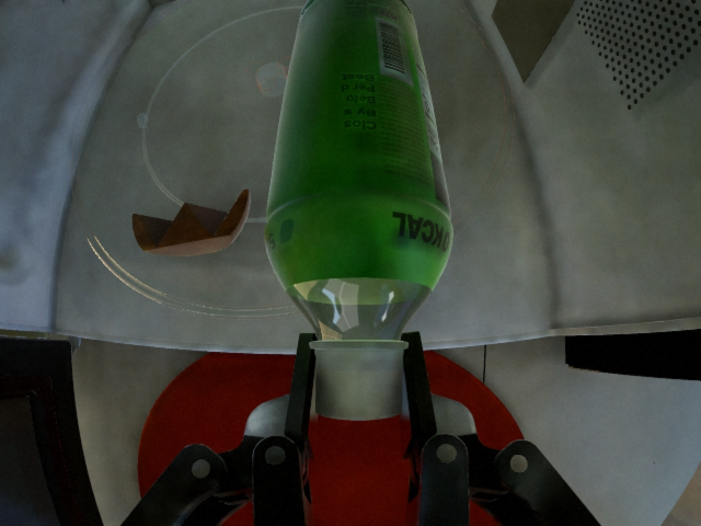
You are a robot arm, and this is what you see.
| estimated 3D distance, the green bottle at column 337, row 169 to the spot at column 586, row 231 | 161 mm |
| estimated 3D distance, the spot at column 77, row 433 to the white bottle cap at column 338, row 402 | 293 mm |
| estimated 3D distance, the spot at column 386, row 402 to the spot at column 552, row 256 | 174 mm |
